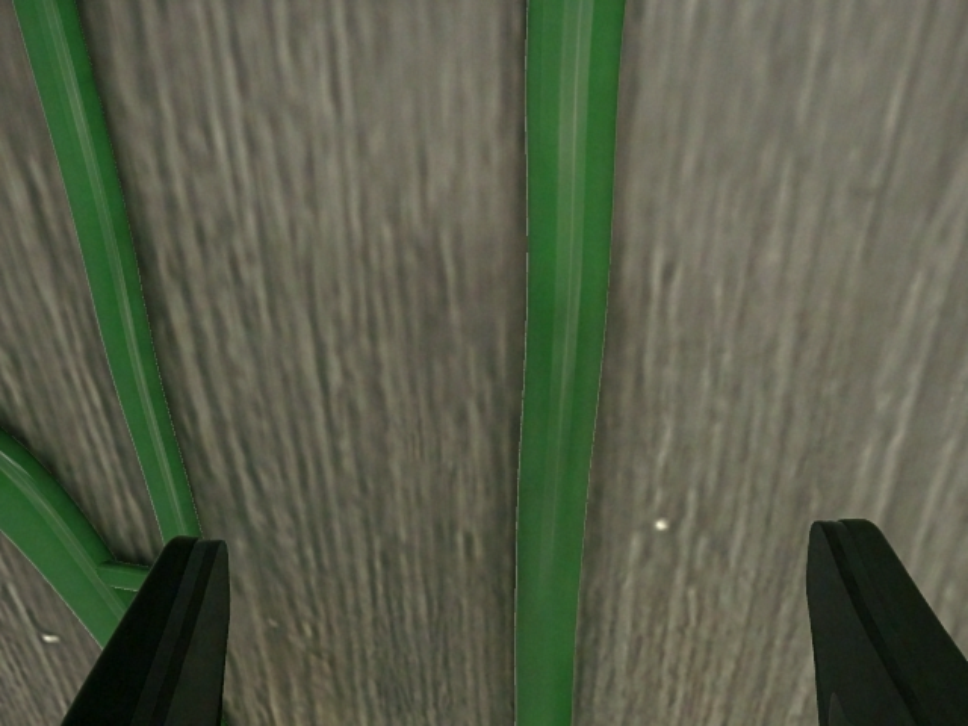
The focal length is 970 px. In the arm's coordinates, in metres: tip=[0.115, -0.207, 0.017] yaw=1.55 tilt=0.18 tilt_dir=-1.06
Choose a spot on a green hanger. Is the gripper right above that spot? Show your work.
Green hanger: at (578, 206)
Going straight down, the gripper lands at: (540, 405)
Gap right in the image ~ 0.003 m
Gap up in the image ~ 0.030 m
Image right, in the arm's axes = (cos(yaw), sin(yaw)) = (cos(1.55), sin(1.55)) = (0.021, 1.000)
Image up, in the arm's axes = (-sin(yaw), cos(yaw)) = (-1.000, 0.021)
Move = gap right * image right + gap up * image up = 0.003 * (0.021, 1.000) + 0.030 * (-1.000, 0.021) = (-0.030, 0.004) m
Goal = tip + move = (0.115, -0.207) + (-0.030, 0.004) = (0.085, -0.203) m
Distance to move = sqrt((-0.030)**2 + 0.004**2) = 0.030 m
Lined up (within 0.02 m)? 0.030 >= 0.02, so no
